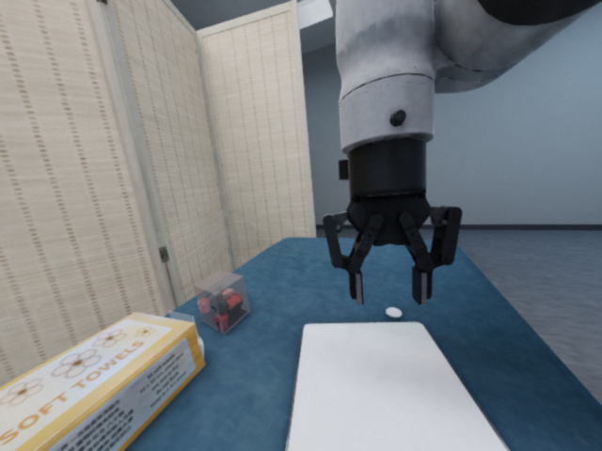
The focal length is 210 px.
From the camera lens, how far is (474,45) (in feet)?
0.531

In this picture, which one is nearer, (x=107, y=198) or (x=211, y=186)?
(x=107, y=198)

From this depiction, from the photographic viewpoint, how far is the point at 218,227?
1.092 metres

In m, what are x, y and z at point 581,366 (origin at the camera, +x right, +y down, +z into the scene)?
(1.341, 0.676, 1.007)

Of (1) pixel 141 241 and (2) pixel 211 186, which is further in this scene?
(2) pixel 211 186

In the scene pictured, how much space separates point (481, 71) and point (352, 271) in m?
0.215

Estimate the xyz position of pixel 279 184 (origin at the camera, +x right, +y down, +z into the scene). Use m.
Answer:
(-0.107, -0.208, 1.070)

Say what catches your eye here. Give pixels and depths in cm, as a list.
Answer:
- clear plastic box (214, 289): 40.3 cm

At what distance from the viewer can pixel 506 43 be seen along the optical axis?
15.1 cm

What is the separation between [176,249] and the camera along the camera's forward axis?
30.06 inches

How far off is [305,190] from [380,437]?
92.1 centimetres

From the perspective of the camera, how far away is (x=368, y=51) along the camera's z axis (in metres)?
0.179

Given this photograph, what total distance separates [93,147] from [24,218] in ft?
0.790

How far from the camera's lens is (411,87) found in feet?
0.564

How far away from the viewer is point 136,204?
0.647 meters

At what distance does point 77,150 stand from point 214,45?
0.796m

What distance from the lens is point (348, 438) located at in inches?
8.87

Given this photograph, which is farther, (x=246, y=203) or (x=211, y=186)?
(x=246, y=203)
